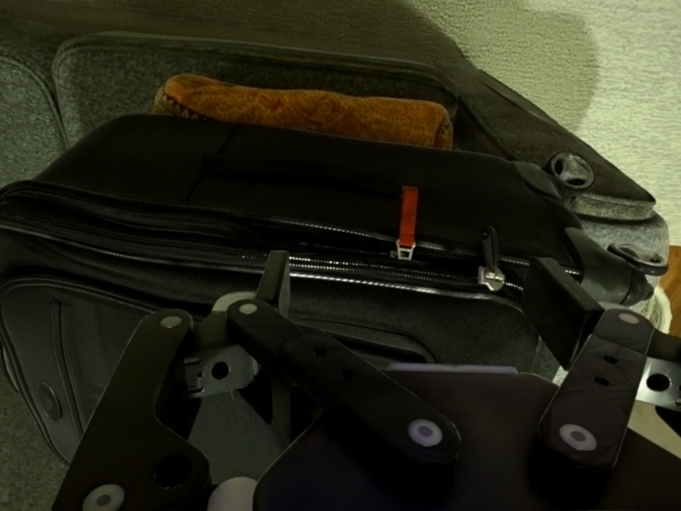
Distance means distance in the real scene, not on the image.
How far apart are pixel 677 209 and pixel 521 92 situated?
614 millimetres

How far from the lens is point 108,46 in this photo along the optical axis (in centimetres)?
56.5

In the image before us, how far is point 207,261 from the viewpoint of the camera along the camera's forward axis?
1.026 feet

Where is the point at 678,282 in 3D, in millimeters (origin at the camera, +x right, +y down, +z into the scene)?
(1080, 86, 1426)

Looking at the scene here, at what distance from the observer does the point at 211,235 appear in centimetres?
30.8

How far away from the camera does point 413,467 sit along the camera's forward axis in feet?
0.227

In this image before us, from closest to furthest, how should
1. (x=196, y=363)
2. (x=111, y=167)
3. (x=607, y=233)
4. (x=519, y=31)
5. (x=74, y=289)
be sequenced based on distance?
(x=196, y=363) < (x=74, y=289) < (x=111, y=167) < (x=607, y=233) < (x=519, y=31)

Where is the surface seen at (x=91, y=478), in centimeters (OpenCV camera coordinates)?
(-3.9, 3.5, 6.7)

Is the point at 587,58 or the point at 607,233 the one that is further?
the point at 587,58

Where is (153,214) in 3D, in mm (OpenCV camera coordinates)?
(-138, -30, 318)

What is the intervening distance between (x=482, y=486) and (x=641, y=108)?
130.0 centimetres

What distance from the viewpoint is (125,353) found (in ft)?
0.309

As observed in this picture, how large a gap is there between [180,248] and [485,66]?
3.113 feet

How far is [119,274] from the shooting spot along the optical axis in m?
0.320

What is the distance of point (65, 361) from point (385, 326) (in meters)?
0.267

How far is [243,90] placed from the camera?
1.608 feet

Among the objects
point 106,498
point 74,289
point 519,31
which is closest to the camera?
point 106,498

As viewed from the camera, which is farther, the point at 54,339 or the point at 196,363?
the point at 54,339

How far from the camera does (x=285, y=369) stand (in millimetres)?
93

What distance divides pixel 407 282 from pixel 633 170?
3.825 feet

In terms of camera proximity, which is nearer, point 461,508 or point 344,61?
point 461,508

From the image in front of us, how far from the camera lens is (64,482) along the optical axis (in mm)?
66

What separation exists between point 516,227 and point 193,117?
35.6cm
